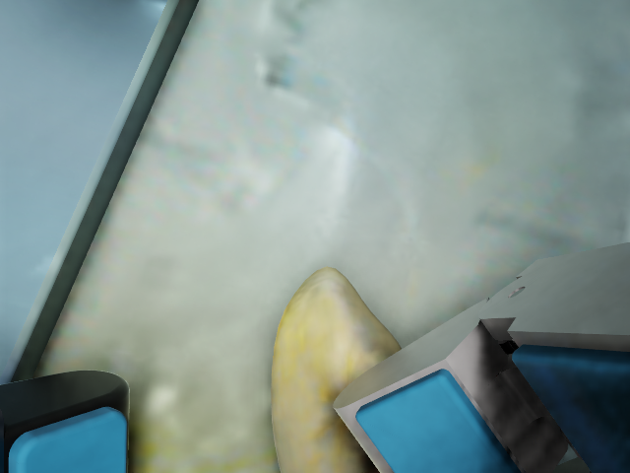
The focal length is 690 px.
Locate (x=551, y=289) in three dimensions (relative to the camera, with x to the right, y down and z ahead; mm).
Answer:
(33, 7, 95)

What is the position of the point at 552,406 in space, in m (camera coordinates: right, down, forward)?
(0.030, 0.022, 0.087)

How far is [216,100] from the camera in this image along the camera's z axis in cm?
14.2

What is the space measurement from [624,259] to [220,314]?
0.082 meters

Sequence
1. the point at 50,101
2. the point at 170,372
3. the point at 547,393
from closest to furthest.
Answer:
the point at 547,393, the point at 50,101, the point at 170,372

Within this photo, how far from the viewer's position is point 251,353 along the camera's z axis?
14.3cm

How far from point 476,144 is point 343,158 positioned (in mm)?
29

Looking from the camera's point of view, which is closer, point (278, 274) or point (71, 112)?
point (71, 112)

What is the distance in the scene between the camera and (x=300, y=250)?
0.472 ft

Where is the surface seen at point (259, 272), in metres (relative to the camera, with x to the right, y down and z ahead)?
(-0.012, 0.007, 0.143)

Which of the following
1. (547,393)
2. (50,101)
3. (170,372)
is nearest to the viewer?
(547,393)

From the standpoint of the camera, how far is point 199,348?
0.467 feet

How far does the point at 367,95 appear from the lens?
0.474 ft

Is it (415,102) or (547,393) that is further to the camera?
(415,102)

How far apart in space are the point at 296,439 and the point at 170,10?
0.085 meters

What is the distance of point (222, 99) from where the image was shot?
5.58 inches

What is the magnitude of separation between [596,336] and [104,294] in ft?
0.326

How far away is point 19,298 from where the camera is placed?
0.397ft

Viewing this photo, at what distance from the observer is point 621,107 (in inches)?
5.90

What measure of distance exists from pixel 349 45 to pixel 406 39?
0.040 ft

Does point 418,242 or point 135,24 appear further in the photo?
point 418,242

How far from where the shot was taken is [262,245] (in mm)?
143
